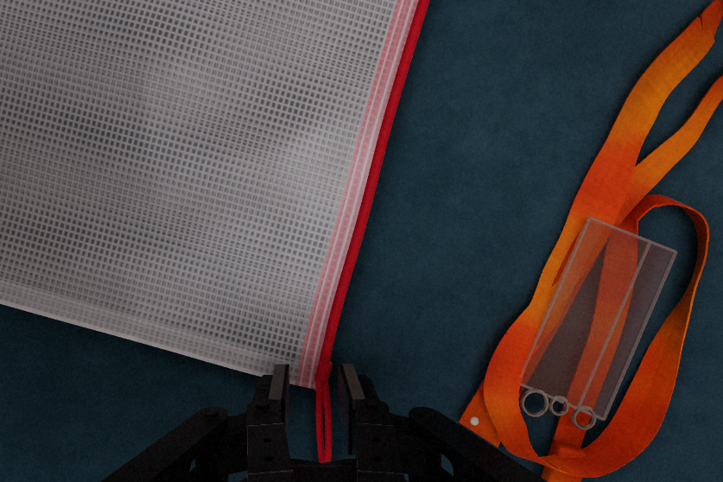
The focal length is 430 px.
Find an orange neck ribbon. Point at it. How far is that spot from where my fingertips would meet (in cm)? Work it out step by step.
Where the fingertips would meet: at (314, 390), depth ≈ 19.9 cm
Orange neck ribbon: at (633, 421), depth ≈ 20.9 cm
Forward = object depth - fingertip depth = 20.9 - 19.9 = 1.0 cm
Right of the fingertips ≈ 15.4 cm
Down from the fingertips ≈ 1.9 cm
Straight-line distance = √(forward² + right² + down²) = √(1.0² + 15.4² + 1.9²) = 15.5 cm
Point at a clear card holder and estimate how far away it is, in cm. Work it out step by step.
Position in the image: (604, 267)
Opposite edges: (546, 309), (636, 347)
Span in pixels = √((636 - 546)² + (347 - 309)²) = 98 px
True span ≈ 4.8 cm
Distance from the camera = focal length × true span / span in pixels = 430 × 4.8 / 98 = 21.1 cm
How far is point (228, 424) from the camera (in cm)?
15.8
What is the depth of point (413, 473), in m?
0.151
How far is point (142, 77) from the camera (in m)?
0.204
